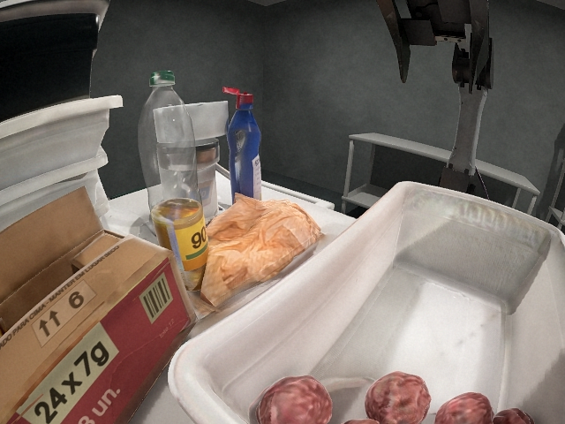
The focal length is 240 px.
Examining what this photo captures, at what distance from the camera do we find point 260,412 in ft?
0.470

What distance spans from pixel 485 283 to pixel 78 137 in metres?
0.640

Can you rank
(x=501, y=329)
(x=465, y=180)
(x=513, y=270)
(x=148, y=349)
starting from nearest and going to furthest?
(x=148, y=349) → (x=501, y=329) → (x=513, y=270) → (x=465, y=180)

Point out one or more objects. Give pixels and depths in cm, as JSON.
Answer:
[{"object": "clear bottle", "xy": [176, 181], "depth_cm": 25.6}, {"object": "blue detergent bottle", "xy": [244, 136], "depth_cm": 43.7}]

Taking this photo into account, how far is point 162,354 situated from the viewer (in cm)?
21.4

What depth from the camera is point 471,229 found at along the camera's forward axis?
0.322 m

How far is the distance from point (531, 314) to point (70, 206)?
636 mm

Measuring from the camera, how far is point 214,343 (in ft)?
0.399

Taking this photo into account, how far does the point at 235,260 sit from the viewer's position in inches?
13.46

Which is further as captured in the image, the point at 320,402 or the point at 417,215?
the point at 417,215

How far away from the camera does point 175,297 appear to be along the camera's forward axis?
0.791 feet

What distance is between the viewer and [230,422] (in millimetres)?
79

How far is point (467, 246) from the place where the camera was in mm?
330

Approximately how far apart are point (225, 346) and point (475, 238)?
40.9 centimetres

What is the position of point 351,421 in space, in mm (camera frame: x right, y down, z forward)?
(53, 161, 133)

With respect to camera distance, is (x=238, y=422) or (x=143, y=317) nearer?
(x=238, y=422)

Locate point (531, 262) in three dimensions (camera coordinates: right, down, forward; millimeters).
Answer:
(413, 84, 248)

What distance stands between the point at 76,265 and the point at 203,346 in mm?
218
